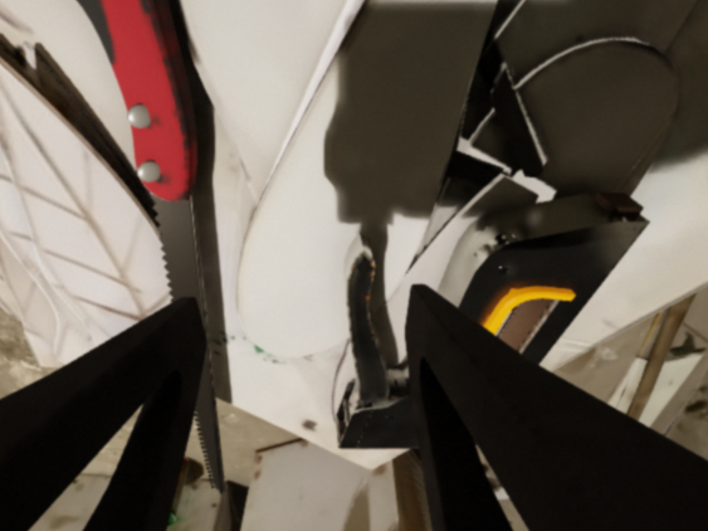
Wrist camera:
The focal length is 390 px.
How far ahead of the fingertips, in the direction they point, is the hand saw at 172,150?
6.9 centimetres.
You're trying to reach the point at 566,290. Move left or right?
Right.
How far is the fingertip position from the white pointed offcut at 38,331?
17.6 centimetres.
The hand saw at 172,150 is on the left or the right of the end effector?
Left.
